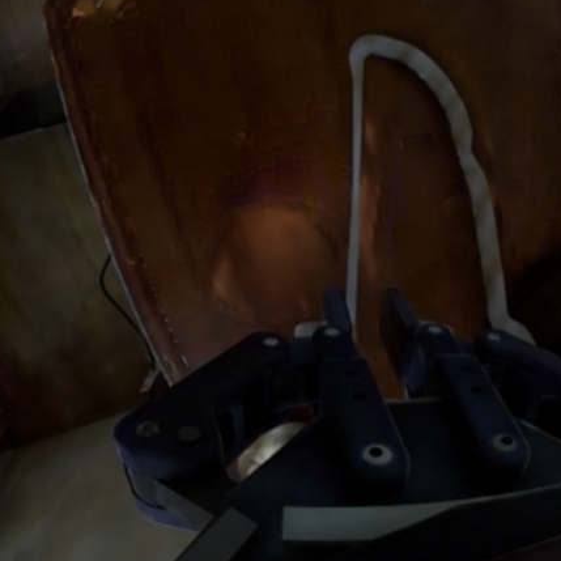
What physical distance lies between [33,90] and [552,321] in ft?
2.31

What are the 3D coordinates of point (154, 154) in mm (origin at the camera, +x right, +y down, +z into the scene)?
(-62, -61, 195)

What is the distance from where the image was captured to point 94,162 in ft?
0.64

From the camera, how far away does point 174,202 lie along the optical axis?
0.20 m

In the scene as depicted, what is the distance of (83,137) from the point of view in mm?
189

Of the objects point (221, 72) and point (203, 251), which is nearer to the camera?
point (221, 72)

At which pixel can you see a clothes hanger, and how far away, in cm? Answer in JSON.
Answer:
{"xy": [480, 213], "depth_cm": 20.8}

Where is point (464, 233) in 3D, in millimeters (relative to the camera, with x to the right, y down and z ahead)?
(107, -27, 230)

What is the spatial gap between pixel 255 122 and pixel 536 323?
205mm

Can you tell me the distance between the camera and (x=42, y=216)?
2.222 ft

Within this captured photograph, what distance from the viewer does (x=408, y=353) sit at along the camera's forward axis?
0.440 feet

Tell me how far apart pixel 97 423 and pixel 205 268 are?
754mm

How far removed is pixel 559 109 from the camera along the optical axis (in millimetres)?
210

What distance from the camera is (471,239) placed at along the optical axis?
9.13 inches

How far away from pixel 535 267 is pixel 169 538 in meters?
0.52

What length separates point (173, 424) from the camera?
3.31 inches

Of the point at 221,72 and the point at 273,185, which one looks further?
the point at 273,185

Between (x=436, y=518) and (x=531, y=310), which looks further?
(x=531, y=310)
